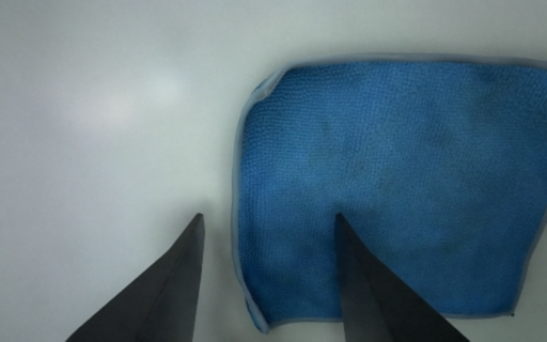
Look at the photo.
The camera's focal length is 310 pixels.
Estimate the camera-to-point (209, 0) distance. 12.5 cm
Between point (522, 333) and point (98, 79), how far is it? 30.1 cm
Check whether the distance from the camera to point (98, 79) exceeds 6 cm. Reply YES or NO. YES
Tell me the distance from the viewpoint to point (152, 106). 14.0 cm
